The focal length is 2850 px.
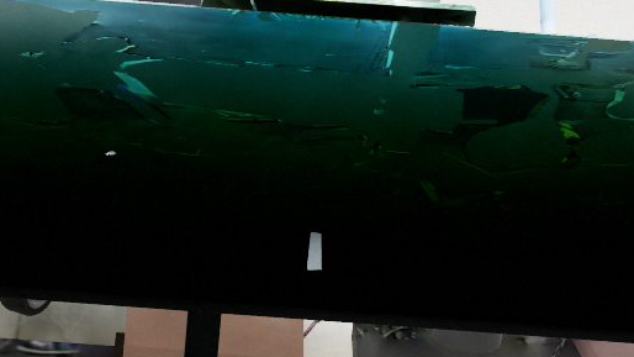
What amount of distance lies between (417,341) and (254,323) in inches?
9.48

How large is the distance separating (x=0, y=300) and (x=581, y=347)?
101.6cm

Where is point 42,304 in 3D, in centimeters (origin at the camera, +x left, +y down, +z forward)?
(43.6, 20.0, 452.1)

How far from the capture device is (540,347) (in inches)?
155.24

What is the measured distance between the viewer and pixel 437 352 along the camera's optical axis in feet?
12.84

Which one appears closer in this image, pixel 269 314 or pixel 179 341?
pixel 269 314

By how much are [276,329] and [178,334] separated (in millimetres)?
135

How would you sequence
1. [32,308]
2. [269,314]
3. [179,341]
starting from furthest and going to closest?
1. [32,308]
2. [179,341]
3. [269,314]

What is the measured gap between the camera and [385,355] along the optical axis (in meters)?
3.90

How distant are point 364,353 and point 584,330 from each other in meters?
0.58

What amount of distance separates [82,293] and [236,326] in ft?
1.70

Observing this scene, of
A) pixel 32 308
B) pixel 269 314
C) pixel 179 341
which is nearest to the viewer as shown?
pixel 269 314

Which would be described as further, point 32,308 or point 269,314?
point 32,308

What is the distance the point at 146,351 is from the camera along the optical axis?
3.78 metres

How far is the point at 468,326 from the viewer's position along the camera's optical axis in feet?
11.08

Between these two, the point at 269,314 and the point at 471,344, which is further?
the point at 471,344

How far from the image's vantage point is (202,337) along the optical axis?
3382 mm

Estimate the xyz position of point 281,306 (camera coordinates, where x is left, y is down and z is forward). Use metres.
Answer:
(0.042, 0.151, 3.361)

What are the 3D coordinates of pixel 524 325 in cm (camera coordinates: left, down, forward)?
(-24.6, 17.4, 337.7)

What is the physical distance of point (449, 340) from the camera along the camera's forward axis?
12.815ft

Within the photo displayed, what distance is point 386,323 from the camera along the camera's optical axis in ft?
11.07

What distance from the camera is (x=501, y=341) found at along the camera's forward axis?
12.955ft

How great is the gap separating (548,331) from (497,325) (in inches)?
2.40
